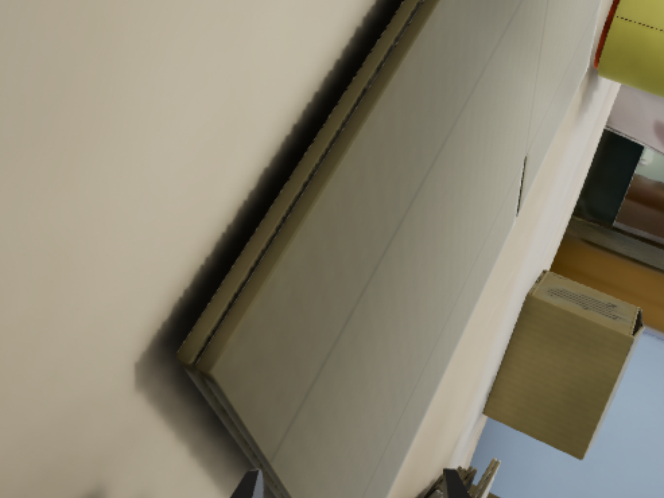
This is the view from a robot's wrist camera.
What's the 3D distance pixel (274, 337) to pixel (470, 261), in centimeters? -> 16.9 cm
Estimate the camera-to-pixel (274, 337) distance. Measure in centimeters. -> 14.4 cm
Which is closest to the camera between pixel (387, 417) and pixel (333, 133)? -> pixel (333, 133)
